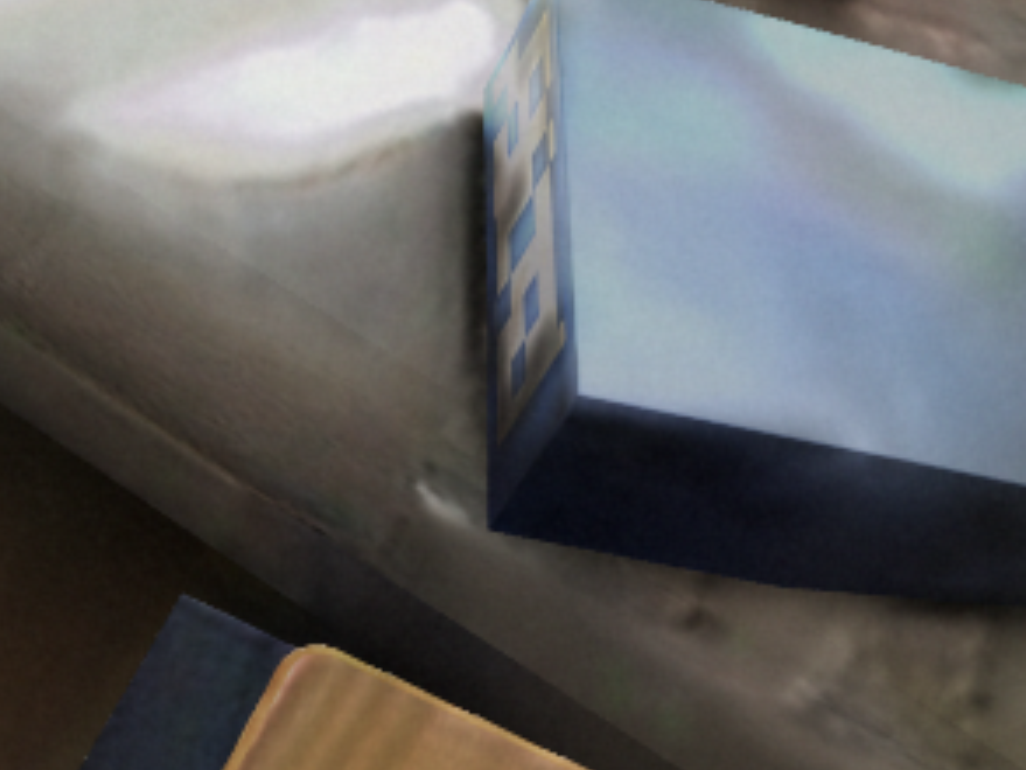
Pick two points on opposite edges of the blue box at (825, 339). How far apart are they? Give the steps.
Physical span: about 27.8 cm
Edge pixels: (778, 587), (882, 49)
Span in pixels = sqrt((882 - 778)^2 + (587 - 49)^2) = 548 px
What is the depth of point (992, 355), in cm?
101.2
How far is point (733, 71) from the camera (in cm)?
105.0
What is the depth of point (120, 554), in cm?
128.7
